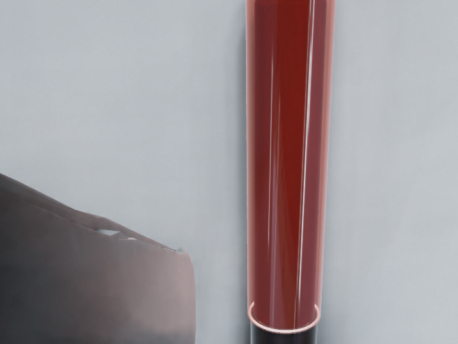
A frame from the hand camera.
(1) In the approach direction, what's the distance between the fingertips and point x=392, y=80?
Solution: Around 43 millimetres
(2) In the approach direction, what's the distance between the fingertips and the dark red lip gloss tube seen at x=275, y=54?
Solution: Around 30 millimetres
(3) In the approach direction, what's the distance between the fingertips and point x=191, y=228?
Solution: Around 36 millimetres
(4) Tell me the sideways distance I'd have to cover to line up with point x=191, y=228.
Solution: Left: 23 millimetres
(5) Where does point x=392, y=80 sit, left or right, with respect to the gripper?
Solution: Right
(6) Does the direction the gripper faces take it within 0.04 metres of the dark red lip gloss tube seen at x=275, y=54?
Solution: Yes
